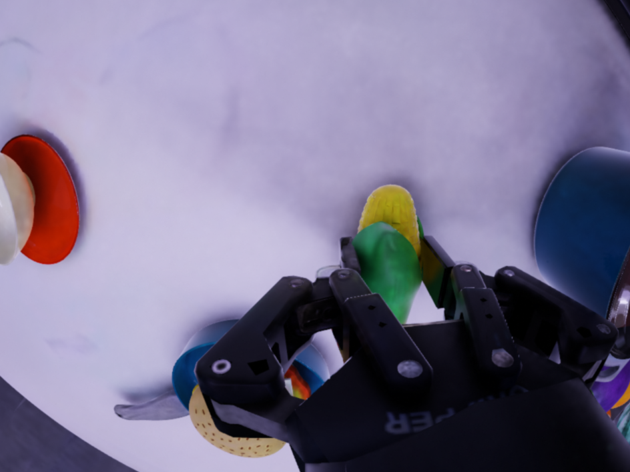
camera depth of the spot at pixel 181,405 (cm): 22.0
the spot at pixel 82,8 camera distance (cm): 12.9
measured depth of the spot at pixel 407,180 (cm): 16.9
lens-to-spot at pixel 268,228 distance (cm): 18.2
